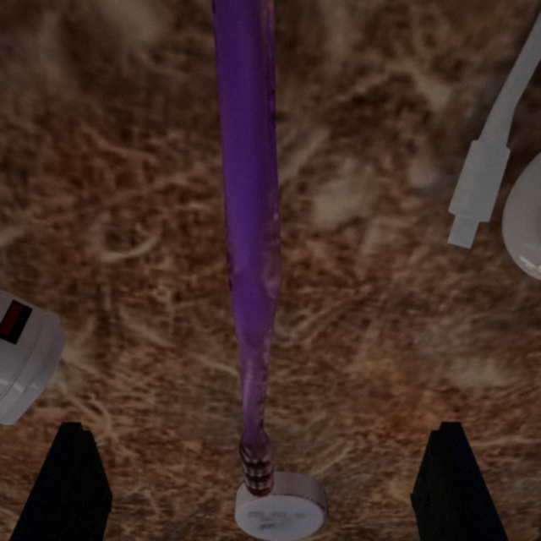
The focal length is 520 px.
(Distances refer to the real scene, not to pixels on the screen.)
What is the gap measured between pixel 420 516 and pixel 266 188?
3.15 inches

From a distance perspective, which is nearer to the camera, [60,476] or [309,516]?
[60,476]

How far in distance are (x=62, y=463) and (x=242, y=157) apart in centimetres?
7.4

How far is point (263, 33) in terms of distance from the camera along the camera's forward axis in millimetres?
105

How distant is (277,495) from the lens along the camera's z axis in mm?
206

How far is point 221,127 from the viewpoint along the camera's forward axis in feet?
0.389

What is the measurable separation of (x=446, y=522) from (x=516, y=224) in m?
0.082

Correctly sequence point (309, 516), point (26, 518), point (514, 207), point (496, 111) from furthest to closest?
point (309, 516) → point (514, 207) → point (496, 111) → point (26, 518)

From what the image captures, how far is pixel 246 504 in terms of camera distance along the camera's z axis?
210 millimetres

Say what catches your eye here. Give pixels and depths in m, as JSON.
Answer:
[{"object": "white cable", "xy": [468, 208], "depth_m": 0.117}, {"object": "purple toothbrush", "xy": [254, 199], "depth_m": 0.126}]

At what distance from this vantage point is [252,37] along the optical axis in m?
0.105

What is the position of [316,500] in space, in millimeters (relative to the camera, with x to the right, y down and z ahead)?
(19, 93, 209)

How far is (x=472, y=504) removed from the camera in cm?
8.8

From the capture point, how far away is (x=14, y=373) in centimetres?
13.7

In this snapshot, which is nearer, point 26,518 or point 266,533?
point 26,518

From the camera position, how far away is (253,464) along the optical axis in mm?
185

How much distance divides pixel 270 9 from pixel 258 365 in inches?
3.93

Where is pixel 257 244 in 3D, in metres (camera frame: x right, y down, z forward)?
(-0.003, -0.007, 0.133)
